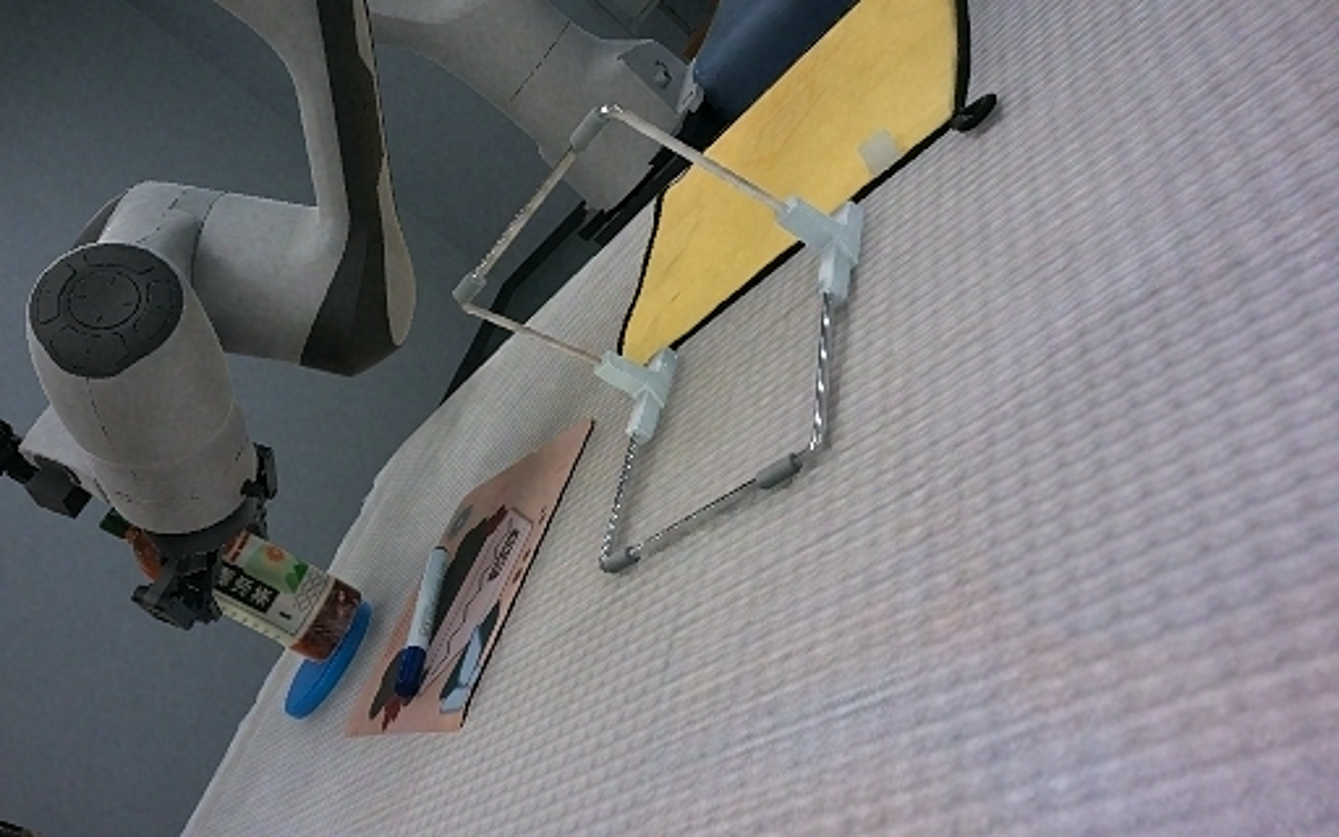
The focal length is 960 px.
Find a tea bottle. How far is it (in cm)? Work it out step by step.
Location: (309, 602)
Edge pixels: (264, 633), (302, 559)
Apparent size = sqrt((302 - 264)^2 + (633 - 559)^2) = 83 px
True size: about 6.1 cm
Distance = focal length * true size / apparent size = 960 * 6.1 / 83 = 70.6 cm
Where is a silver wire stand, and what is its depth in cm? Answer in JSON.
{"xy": [631, 377], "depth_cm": 53.2}
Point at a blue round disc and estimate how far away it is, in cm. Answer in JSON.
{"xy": [304, 694], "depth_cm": 75.0}
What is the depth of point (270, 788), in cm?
72.6
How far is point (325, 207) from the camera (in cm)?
53.7
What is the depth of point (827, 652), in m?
0.299
